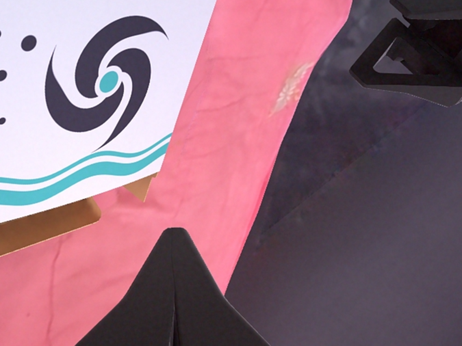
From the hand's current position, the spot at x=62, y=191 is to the left.
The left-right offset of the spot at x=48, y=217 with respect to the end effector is nine centimetres to the left.
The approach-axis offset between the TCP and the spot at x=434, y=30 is twenty-six centimetres.
